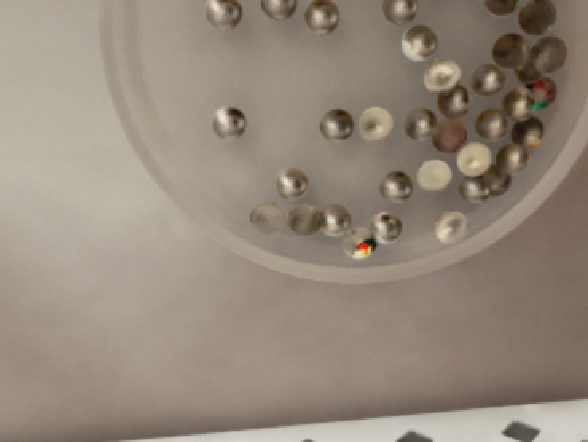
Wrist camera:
<question>how far away is the small round beads seen at (518, 106) from the silver bead seen at (397, 182)
Answer in mm. Leave out the unit.</question>
<answer>28</answer>
<question>For the small round beads seen at (518, 106) and the spot at (215, 439), which is farther from the camera?</question>
<answer>spot at (215, 439)</answer>
<question>Say the depth of the silver bead seen at (397, 182). Answer in mm. Leave out the unit.</question>
<answer>142</answer>
<question>how far away is the spot at (475, 193) from the camera in this shot
Answer in mm. Leave out the unit.</question>
<answer>142</answer>
<question>Distance of the spot at (496, 107) relative to the spot at (215, 439), in mm? Leave out the unit.</question>
<answer>96</answer>
<question>The spot at (286, 174) is how far from the camera, in mm? Leave out the unit.</question>
<answer>142</answer>
